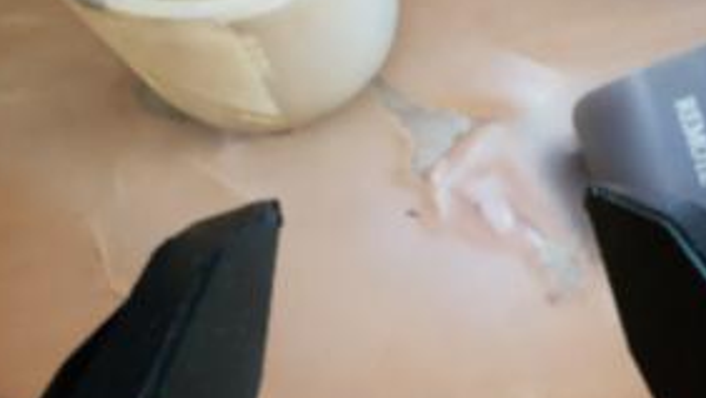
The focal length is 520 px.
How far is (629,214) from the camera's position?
0.077m

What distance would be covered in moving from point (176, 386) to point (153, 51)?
0.383ft

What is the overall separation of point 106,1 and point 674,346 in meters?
0.143

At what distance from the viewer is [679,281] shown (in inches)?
2.50

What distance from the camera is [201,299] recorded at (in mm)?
66

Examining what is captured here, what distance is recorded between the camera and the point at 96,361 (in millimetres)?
58

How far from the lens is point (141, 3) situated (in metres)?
0.138

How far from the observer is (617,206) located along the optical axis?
0.082 metres

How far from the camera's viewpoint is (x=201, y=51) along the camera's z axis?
0.485 feet

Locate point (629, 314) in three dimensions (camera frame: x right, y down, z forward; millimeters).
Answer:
(46, 19, 80)

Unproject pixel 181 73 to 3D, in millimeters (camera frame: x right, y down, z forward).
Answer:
(-47, -36, 162)

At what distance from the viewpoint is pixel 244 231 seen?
0.083m

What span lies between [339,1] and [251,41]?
0.086 ft

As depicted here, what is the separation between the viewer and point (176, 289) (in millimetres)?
66

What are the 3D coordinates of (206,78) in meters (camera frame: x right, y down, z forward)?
(-0.040, -0.035, 0.162)
